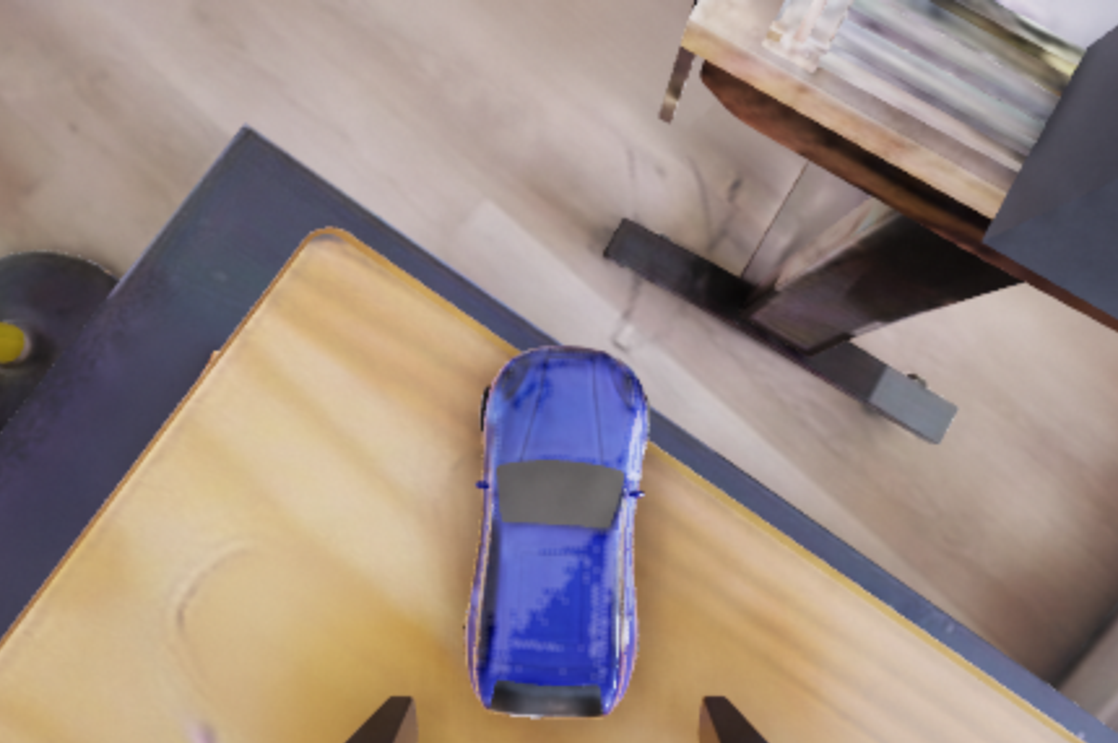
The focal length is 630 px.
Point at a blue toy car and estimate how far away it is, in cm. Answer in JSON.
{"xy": [581, 554], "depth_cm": 10.8}
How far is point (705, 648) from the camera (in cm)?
12.9
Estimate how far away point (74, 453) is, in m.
0.658
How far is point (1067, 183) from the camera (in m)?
0.314
